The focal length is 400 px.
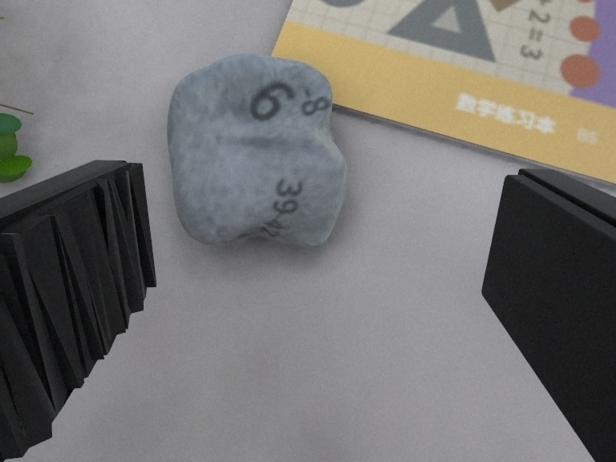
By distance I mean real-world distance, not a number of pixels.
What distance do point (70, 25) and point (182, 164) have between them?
13.8 cm

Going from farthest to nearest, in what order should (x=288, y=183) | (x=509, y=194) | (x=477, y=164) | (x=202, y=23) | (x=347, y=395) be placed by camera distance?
(x=202, y=23) → (x=477, y=164) → (x=347, y=395) → (x=288, y=183) → (x=509, y=194)

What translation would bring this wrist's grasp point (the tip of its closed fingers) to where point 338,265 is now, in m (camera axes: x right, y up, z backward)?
(0.013, -0.017, -0.115)

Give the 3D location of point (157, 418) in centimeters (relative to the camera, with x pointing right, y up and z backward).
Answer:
(-6.9, -8.6, -18.5)

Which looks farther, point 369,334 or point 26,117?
point 26,117

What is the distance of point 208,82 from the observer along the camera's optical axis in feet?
0.563

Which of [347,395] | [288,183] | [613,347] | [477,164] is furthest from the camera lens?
[477,164]

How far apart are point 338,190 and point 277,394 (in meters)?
0.098

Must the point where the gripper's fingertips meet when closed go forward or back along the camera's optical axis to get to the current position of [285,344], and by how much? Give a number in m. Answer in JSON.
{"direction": "forward", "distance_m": 0.107}

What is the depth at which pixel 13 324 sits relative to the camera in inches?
1.90

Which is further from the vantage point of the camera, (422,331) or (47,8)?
(47,8)

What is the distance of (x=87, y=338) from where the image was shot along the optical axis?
6.4 centimetres

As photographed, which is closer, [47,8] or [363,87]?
[363,87]

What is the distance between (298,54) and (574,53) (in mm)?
150

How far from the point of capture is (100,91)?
0.223 meters

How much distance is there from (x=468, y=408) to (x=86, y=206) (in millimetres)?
183

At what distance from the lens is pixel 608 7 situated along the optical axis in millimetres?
224

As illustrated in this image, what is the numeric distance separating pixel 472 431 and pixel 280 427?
0.087 metres

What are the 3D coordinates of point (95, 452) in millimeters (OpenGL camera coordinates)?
(-97, -101, -182)

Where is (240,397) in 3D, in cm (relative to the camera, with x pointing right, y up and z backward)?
(-3.1, -7.7, -18.7)

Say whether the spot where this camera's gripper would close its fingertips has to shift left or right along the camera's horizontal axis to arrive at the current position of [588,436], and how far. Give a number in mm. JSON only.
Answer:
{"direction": "right", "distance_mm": 34}

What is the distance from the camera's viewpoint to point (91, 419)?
18.6cm

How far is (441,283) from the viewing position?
0.197 m

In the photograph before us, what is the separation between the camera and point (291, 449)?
0.181m

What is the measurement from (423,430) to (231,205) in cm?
13.2

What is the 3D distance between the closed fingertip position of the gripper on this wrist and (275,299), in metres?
0.118

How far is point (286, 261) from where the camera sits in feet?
0.657
